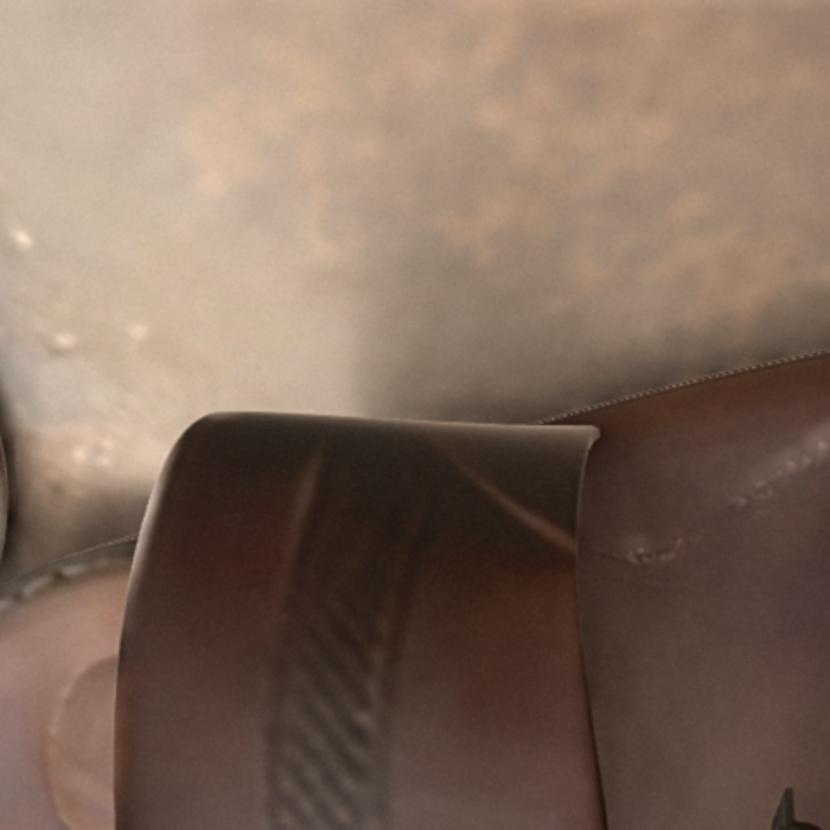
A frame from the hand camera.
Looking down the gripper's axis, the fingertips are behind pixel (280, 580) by 22 millimetres.
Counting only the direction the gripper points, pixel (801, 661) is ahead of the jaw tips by 47 millimetres.
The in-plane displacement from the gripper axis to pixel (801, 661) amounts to 65 millimetres to the right and 13 millimetres down.
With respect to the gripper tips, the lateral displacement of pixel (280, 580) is 14 millimetres to the left.
